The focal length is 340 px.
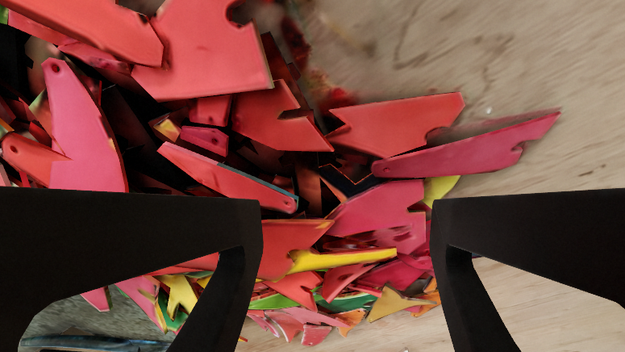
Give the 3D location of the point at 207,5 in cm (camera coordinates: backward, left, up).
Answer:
(-11.4, 3.2, 5.4)

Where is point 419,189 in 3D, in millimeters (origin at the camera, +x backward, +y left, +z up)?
(-153, -51, -6)

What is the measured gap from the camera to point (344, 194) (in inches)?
6.20

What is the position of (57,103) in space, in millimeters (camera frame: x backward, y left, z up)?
(-130, 87, 25)

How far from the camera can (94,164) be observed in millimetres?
133

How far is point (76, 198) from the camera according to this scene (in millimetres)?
34

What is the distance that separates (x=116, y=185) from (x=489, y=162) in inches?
5.94

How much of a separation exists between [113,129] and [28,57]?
37mm

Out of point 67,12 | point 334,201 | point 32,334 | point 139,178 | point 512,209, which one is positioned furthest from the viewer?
point 32,334

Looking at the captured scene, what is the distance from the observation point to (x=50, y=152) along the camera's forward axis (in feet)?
0.44

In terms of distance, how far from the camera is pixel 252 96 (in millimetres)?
133

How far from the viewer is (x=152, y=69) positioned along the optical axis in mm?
132

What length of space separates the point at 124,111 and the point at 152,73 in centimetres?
2.1

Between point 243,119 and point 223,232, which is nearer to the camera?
point 223,232

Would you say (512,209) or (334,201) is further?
(334,201)

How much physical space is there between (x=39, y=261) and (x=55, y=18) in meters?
0.12

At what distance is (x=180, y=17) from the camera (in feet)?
0.39

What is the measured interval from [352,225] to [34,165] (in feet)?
0.42

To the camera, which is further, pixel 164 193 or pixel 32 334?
pixel 32 334

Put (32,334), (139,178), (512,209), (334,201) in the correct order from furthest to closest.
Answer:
(32,334)
(334,201)
(139,178)
(512,209)

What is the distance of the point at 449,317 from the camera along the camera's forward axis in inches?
2.65

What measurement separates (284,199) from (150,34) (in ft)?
0.23

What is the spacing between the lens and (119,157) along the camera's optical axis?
0.13 metres
